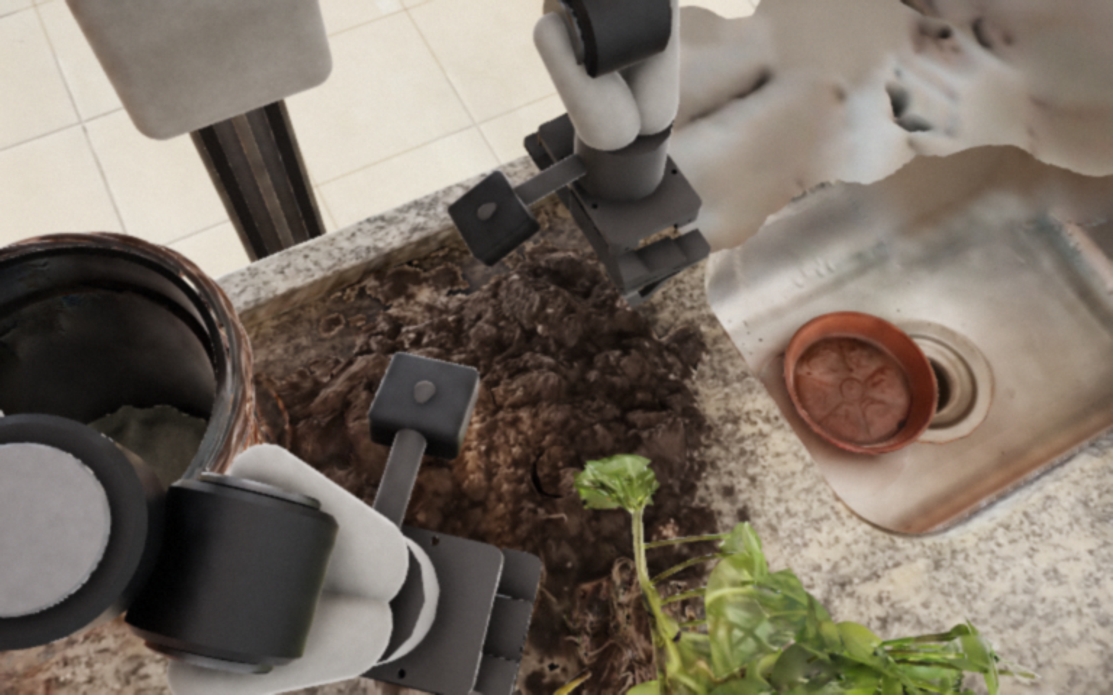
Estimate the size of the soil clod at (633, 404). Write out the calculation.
Physical span ≈ 3.4 cm
Opposite edges: (621, 392), (654, 425)
Apparent span = √((654 - 621)² + (425 - 392)²) = 47 px
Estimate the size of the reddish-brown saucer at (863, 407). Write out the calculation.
Physical span ≈ 14.4 cm
Opposite edges: (784, 382), (937, 382)
Apparent span = 937 - 784 = 153 px
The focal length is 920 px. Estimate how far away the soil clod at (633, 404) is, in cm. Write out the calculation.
Depth = focal length · physical span / apparent span = 920 · 3.4 / 47 = 66.6 cm
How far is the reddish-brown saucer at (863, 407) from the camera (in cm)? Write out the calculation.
Depth = focal length · physical span / apparent span = 920 · 14.4 / 153 = 86.6 cm
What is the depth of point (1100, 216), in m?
0.892
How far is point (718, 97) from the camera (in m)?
0.718
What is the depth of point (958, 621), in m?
0.618
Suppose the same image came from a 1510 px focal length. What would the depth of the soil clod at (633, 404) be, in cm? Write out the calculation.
Depth = focal length · physical span / apparent span = 1510 · 3.4 / 47 = 109.2 cm
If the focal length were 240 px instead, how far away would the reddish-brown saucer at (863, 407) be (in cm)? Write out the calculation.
Depth = focal length · physical span / apparent span = 240 · 14.4 / 153 = 22.6 cm
